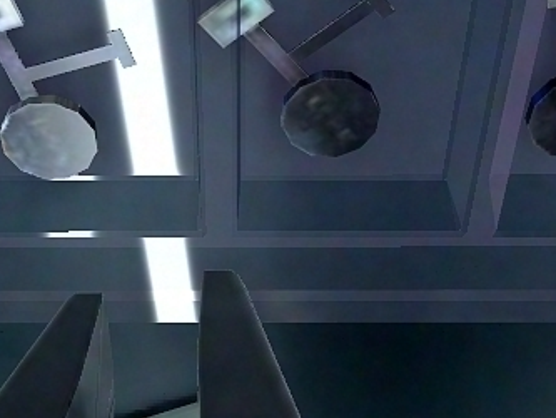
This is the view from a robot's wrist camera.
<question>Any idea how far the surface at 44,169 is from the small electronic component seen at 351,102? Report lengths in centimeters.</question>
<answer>It's about 4.2 cm.</answer>
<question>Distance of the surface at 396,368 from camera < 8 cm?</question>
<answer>No</answer>
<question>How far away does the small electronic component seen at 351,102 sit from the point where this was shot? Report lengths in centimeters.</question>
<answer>Around 13.7 cm.</answer>
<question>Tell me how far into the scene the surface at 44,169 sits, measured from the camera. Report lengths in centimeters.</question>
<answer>Estimated at 14.2 cm.</answer>
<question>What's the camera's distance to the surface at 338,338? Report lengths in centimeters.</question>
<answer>That's 17.4 cm.</answer>
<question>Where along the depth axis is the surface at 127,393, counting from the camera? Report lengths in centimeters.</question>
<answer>Somewhere near 18.2 cm.</answer>
